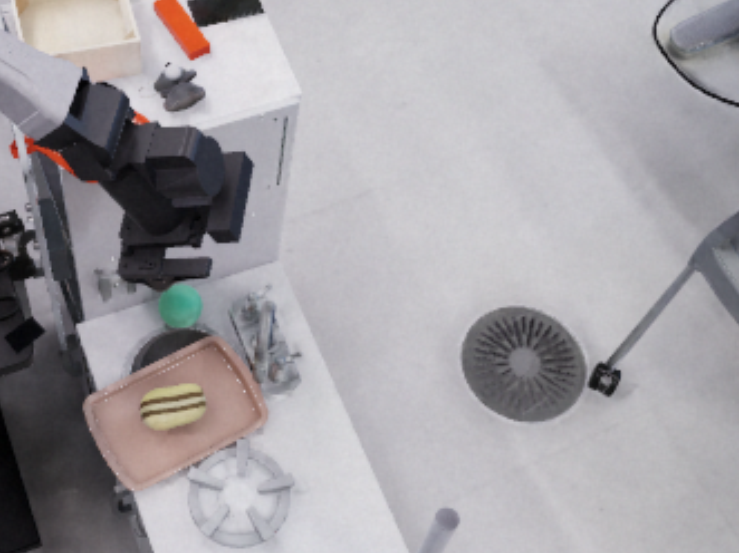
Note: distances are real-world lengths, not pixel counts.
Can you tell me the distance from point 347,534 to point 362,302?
0.726m

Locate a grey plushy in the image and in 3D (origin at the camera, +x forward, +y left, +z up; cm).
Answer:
[181, 88], at (137.8, 21.4, 21.5)

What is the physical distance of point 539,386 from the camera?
7.237 feet

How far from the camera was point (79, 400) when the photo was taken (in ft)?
6.850

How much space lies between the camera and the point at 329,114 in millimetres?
2433

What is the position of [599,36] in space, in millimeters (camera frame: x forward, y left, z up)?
(2611, -489, 511)

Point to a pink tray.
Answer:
(114, 438)

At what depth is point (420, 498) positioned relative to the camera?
208.2 centimetres

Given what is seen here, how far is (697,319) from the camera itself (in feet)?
7.582

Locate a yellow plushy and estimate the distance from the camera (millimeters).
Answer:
(166, 411), 1571 millimeters

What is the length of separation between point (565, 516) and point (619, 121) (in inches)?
33.47

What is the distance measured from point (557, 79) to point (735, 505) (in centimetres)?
92.7

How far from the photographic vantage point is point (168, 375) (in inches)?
64.71

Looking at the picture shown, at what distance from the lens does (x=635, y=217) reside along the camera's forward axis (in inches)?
94.61

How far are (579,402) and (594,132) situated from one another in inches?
23.49

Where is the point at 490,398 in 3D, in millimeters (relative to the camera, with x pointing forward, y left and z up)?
(2183, -212, -215)

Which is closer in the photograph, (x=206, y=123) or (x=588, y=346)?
(x=206, y=123)

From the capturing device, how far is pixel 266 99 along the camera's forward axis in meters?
1.420

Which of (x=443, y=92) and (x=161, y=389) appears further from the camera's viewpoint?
(x=443, y=92)

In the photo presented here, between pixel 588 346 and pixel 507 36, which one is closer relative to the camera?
pixel 588 346

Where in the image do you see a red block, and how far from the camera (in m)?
(177, 25), 1.436 m
